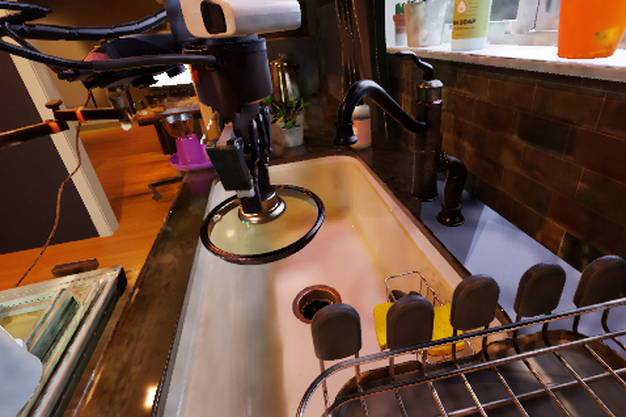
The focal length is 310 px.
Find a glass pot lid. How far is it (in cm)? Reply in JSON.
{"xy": [283, 220], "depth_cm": 36.6}
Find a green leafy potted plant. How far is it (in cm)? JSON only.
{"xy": [292, 129], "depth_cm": 97.3}
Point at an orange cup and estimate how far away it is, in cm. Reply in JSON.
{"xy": [584, 15], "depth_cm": 35.1}
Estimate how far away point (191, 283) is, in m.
0.51
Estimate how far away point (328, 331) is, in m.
0.24
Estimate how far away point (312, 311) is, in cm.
76.2
